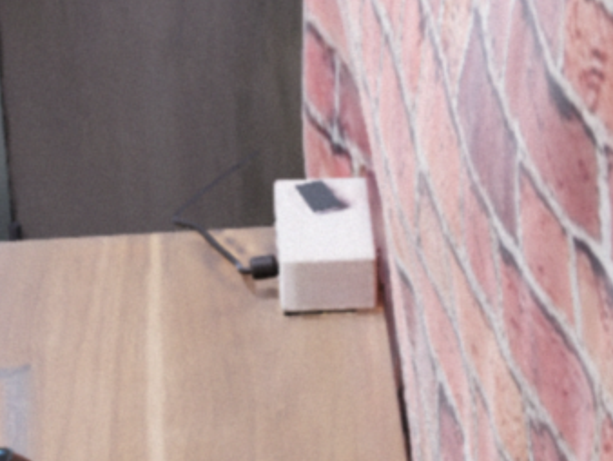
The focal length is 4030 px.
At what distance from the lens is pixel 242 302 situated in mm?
3009

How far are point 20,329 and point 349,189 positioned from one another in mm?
278

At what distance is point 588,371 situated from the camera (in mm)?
1909

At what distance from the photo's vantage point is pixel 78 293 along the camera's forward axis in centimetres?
303.4

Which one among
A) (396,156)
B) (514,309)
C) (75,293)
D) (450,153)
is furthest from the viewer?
(75,293)

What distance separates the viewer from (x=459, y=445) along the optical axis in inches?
91.25

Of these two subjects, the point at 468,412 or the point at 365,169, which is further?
the point at 365,169

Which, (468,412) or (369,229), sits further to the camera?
(369,229)

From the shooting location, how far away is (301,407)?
2.86 m

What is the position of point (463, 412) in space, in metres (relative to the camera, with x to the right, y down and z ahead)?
(0.090, 0.104, 2.298)

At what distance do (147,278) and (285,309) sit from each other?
0.13 m

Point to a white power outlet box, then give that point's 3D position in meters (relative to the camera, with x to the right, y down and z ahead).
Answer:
[338,213], at (0.024, -0.013, 3.031)

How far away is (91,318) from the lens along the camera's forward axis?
9.829 ft

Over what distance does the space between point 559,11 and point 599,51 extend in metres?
0.07

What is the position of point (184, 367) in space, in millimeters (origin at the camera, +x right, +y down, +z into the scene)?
(-89, 99, 2920)

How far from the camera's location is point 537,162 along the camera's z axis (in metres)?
1.93

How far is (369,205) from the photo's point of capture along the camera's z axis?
3.04 m

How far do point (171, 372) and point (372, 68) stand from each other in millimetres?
439
